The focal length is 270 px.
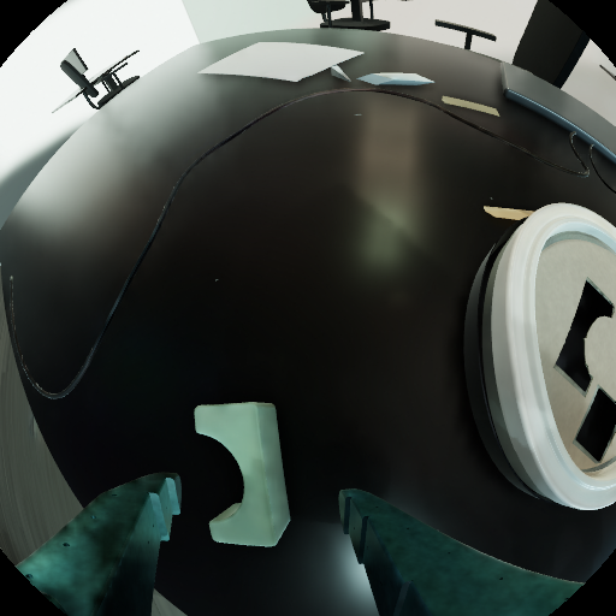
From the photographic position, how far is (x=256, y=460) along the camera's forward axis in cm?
8.9

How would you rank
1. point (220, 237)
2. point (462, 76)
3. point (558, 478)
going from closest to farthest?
1. point (558, 478)
2. point (220, 237)
3. point (462, 76)

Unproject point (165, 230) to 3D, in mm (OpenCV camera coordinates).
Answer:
(-107, -58, 177)

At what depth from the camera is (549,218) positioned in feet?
0.332

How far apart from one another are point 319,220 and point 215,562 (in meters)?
0.210

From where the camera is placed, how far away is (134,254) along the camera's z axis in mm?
175

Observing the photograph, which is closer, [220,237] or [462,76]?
[220,237]

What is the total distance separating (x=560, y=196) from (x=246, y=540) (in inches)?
12.00

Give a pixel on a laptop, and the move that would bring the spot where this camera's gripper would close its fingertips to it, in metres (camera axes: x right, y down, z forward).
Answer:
(527, 96), offset (0.273, -0.307, 0.116)

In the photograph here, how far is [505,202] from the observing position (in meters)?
0.144

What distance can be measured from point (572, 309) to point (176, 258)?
24.0 centimetres

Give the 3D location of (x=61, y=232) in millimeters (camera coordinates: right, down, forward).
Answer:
(-296, -91, 219)

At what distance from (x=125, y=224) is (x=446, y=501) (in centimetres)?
29.7

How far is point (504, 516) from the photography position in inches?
3.22

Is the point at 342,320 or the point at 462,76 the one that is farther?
the point at 462,76

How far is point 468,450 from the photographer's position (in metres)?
0.100

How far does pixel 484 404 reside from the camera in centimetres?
9.3

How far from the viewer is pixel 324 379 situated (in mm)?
124

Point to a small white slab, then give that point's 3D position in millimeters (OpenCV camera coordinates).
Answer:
(415, 78), at (116, -248, 200)

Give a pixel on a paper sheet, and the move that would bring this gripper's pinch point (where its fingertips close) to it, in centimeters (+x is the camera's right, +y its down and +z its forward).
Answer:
[265,64], offset (-5.8, -41.3, 22.3)

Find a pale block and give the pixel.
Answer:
(266,499)
